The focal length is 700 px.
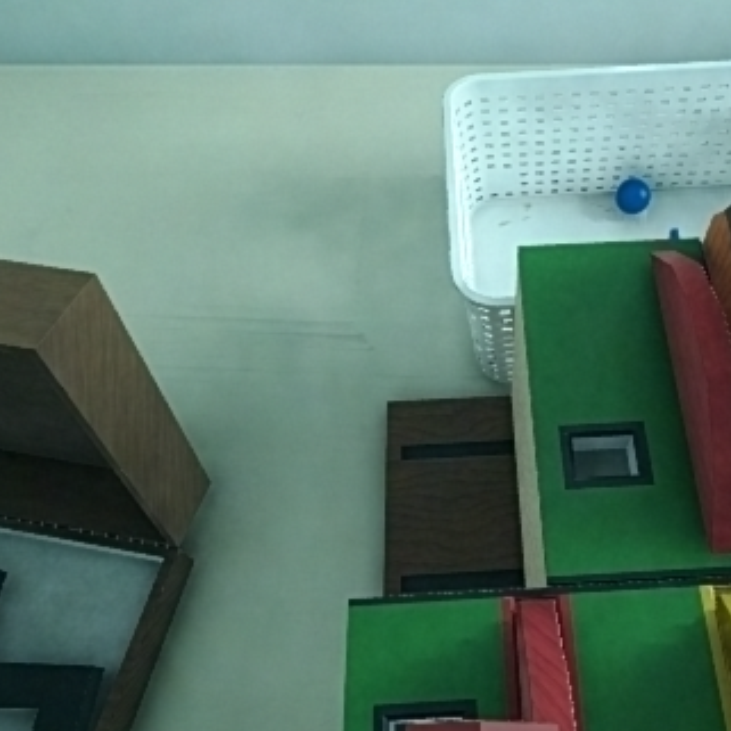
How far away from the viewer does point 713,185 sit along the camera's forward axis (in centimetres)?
41.1

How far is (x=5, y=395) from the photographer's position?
13.25 inches

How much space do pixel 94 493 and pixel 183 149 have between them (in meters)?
0.250

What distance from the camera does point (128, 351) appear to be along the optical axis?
0.921 feet

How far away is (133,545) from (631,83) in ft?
1.119

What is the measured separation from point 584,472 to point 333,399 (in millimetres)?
189

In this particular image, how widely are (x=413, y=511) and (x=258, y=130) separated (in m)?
0.297

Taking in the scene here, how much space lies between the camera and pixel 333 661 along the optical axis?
31.9 cm

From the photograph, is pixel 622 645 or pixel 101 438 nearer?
pixel 622 645

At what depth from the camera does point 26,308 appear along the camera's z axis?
0.817 ft

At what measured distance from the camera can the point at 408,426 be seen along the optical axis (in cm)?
36.1

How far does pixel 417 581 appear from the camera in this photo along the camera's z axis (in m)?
0.321

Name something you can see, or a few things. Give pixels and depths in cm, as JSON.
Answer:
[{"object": "white basket", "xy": [481, 281], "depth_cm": 40.6}]

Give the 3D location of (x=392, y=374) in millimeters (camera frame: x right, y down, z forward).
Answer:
(18, 6, 388)

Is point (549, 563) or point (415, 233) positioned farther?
point (415, 233)

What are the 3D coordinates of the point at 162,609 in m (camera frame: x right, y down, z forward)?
(-0.087, 0.111, 0.332)

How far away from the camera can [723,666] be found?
0.173 metres

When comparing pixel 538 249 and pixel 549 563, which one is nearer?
pixel 549 563
